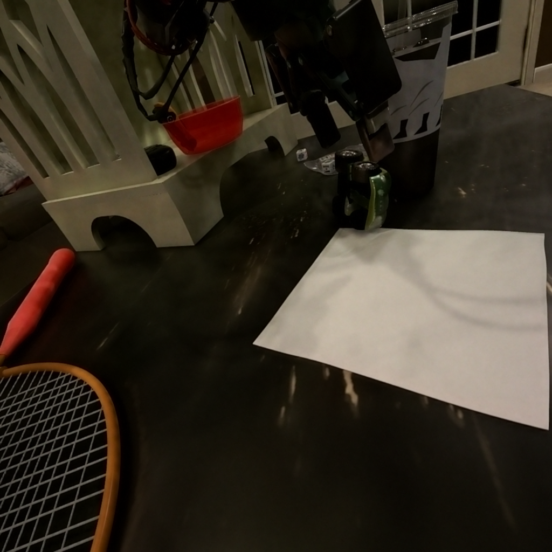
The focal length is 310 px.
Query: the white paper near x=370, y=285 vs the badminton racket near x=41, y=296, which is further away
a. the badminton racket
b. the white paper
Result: a
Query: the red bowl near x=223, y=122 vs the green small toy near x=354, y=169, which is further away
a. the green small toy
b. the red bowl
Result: b
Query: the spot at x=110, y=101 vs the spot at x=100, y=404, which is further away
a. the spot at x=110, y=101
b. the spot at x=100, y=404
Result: a
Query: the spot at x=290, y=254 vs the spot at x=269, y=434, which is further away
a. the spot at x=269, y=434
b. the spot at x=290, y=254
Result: b
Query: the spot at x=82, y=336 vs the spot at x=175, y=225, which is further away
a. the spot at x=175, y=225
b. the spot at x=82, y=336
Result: a
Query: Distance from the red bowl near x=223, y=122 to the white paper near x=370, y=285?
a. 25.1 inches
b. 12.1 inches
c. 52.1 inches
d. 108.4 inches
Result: b
